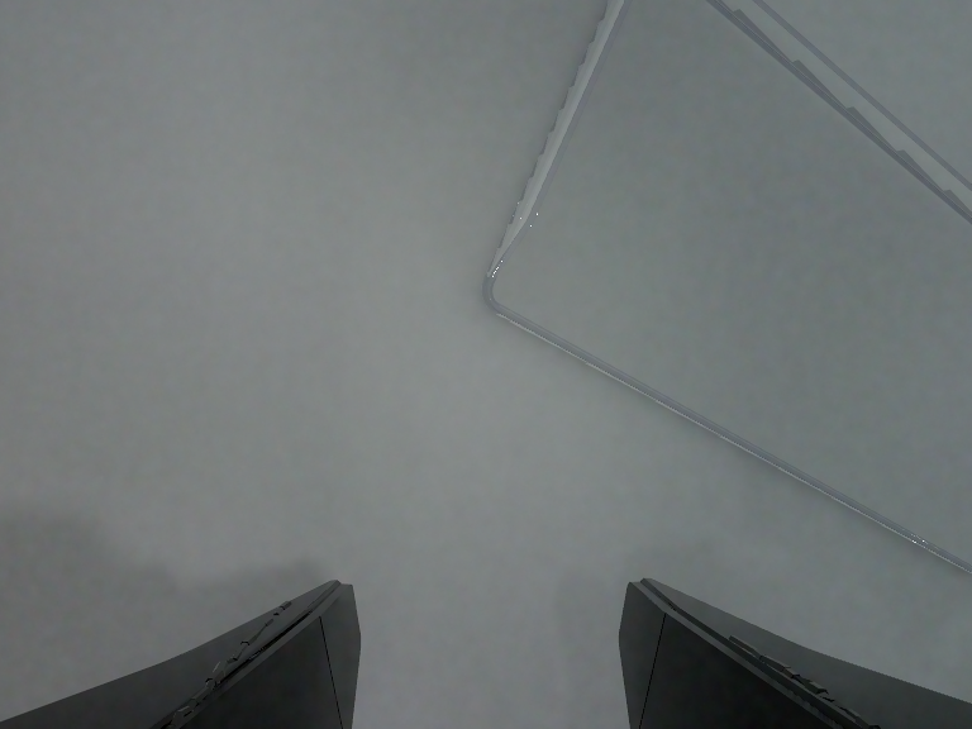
- Sideways, where's the spot at (x=208, y=558) compared to the fingertips?
- 5.9 cm to the left
- To grab the spot at (x=901, y=17), do I steer left or right?
- right
- does the gripper need to shift left to line up with the spot at (x=938, y=49)
- no
- What forward advance puts the fingertips level with the spot at (x=901, y=17)?
- ~20.2 cm
- How far does the hand need to go straight ahead to be even with the spot at (x=208, y=558)?
- ~5.3 cm
